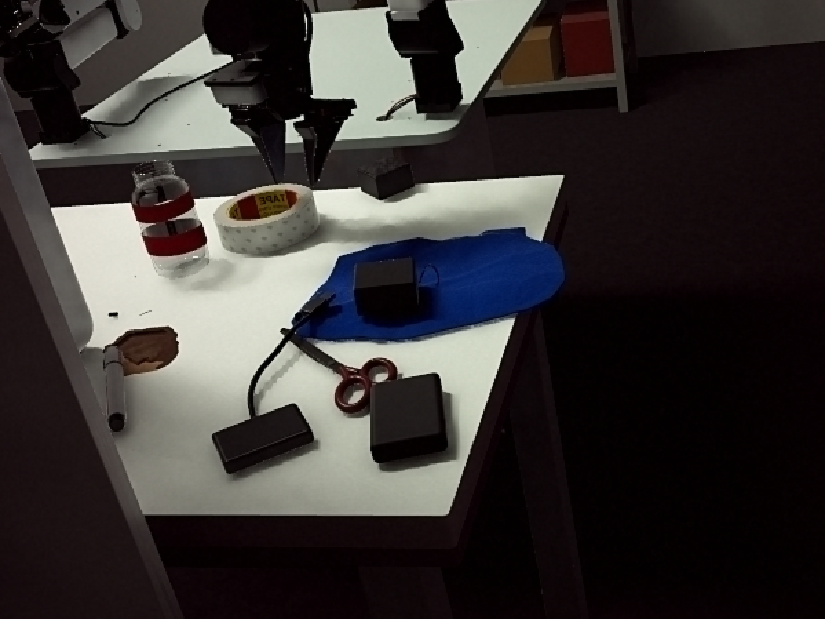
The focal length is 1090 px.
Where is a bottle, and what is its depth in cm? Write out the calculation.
Position in the image: (185, 251)
Endpoints: (149, 161), (187, 275)
Size in the image = √((187 − 149)² + (275 − 161)²) = 120 px
True size ≈ 12.8 cm
Distance = focal length × true size ÷ size in the image = 1090 × 12.8 ÷ 120 = 116.3 cm
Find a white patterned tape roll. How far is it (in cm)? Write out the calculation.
Position in the image: (265, 225)
Endpoints: (217, 231), (316, 206)
Size in the image = √((316 − 217)² + (231 − 206)²) = 102 px
True size ≈ 11.3 cm
Distance = focal length × true size ÷ size in the image = 1090 × 11.3 ÷ 102 = 120.8 cm
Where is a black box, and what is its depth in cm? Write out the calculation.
Position in the image: (378, 179)
Endpoints: (360, 187), (411, 168)
Size in the image = √((411 − 360)² + (187 − 168)²) = 54 px
True size ≈ 6.8 cm
Distance = focal length × true size ÷ size in the image = 1090 × 6.8 ÷ 54 = 137.3 cm
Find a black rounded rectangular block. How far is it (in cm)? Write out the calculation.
Position in the image: (397, 436)
Endpoints: (370, 424), (444, 411)
Size in the image = √((444 − 370)² + (424 − 411)²) = 75 px
True size ≈ 5.9 cm
Distance = focal length × true size ÷ size in the image = 1090 × 5.9 ÷ 75 = 85.7 cm
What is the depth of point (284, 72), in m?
1.158
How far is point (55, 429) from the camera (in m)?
0.772
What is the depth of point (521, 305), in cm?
101.8
